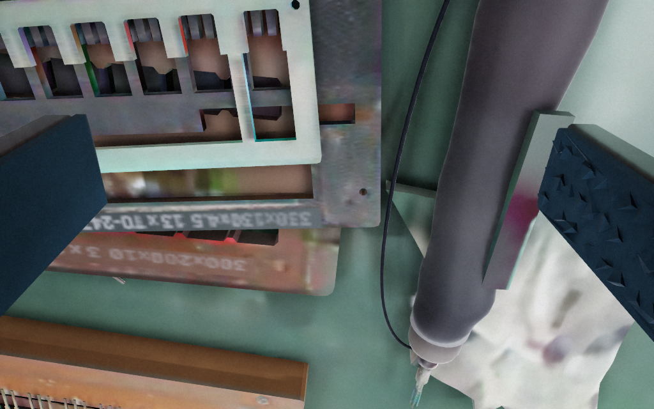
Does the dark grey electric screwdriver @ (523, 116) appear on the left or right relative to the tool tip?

right

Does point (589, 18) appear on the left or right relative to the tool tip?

right

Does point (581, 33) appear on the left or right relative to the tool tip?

right

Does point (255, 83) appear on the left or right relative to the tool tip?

left

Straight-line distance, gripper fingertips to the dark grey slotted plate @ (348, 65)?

85mm

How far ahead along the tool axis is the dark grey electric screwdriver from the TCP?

64mm

